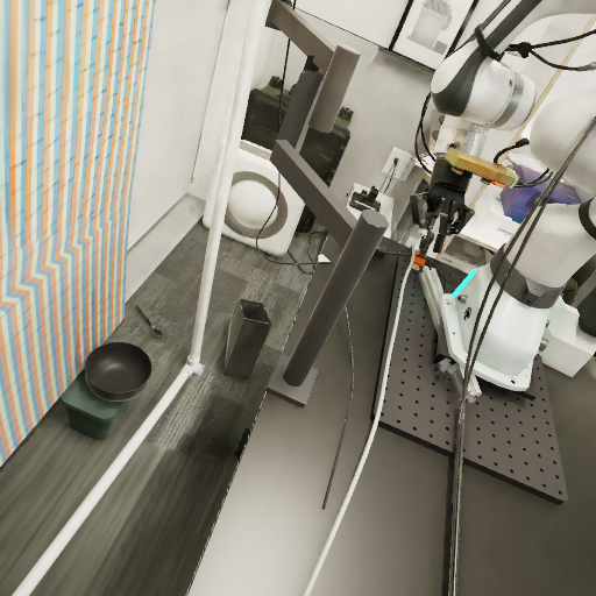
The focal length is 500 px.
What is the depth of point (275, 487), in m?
0.595
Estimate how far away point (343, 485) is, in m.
0.627
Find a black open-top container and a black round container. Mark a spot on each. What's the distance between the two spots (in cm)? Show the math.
Black open-top container: at (255, 330), depth ~ 165.8 cm
Black round container: at (122, 375), depth ~ 149.9 cm
Offset across the image ~ 40.1 cm
Depth offset = 165.8 - 149.9 = 15.9 cm
Distance = sqrt(offset across the image**2 + depth offset**2) = sqrt(40.1**2 + 15.9**2) = 43.1 cm
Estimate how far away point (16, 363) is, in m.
1.099
